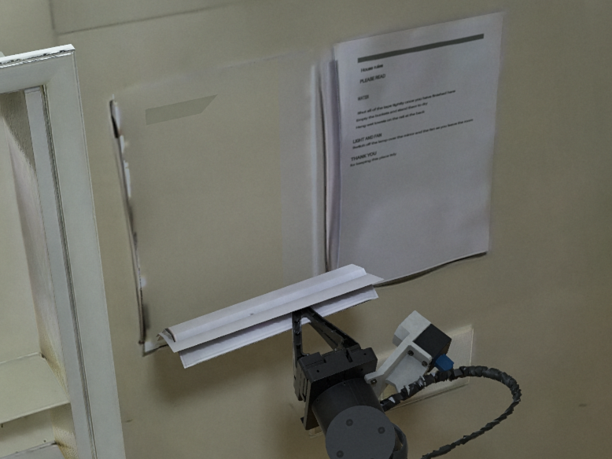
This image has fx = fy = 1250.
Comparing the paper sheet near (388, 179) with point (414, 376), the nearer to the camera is point (414, 376).
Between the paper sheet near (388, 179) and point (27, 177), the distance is 40.8 cm.
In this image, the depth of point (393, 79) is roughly 127.3 cm.
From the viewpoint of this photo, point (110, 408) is 116.7 cm away.
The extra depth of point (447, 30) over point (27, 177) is 19.0 cm.
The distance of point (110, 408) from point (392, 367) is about 26.6 cm.
